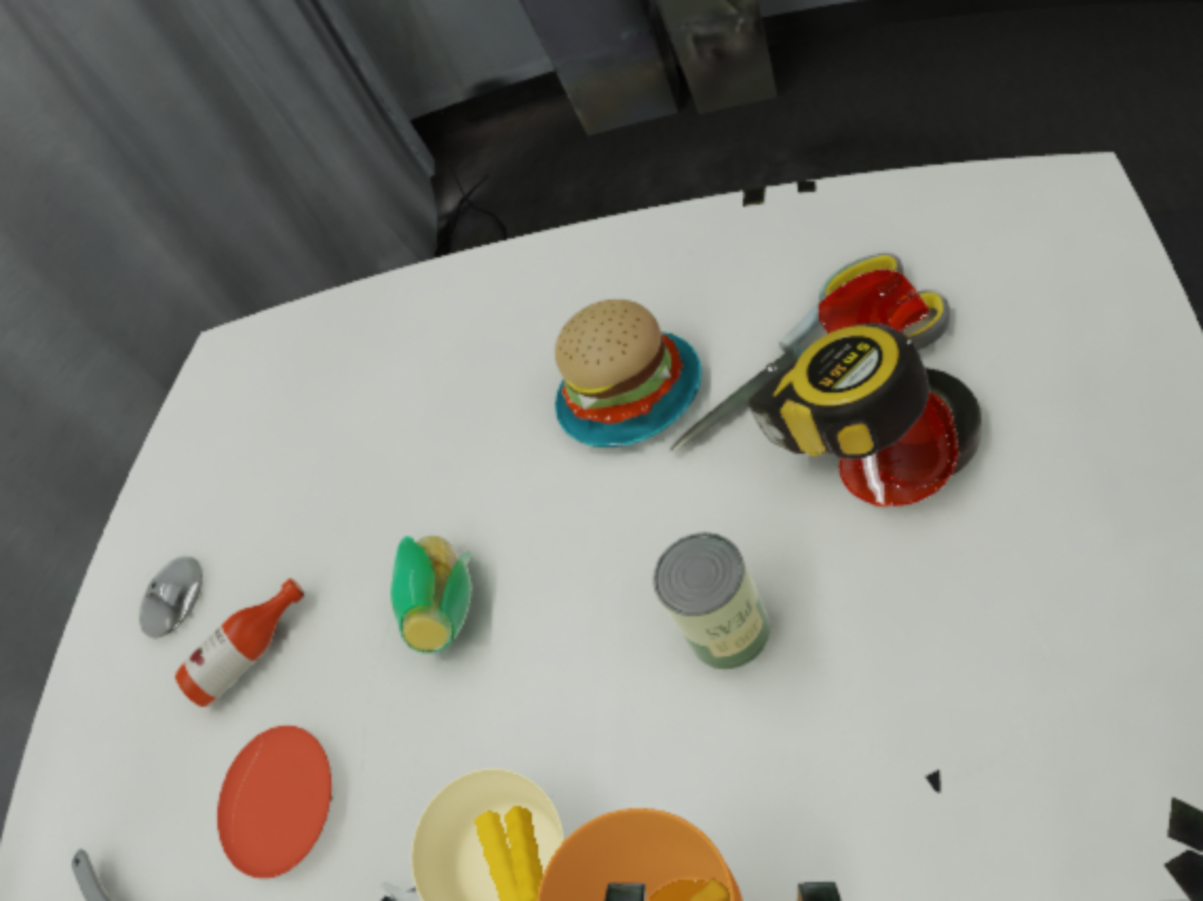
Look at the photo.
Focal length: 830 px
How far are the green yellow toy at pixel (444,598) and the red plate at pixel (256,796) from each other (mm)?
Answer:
179mm.
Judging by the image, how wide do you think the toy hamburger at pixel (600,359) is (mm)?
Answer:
66mm.
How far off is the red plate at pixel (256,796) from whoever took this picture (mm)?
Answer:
449mm.
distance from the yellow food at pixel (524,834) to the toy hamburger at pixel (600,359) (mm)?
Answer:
269mm.
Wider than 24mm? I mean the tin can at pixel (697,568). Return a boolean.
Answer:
True
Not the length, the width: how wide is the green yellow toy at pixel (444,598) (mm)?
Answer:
46mm.
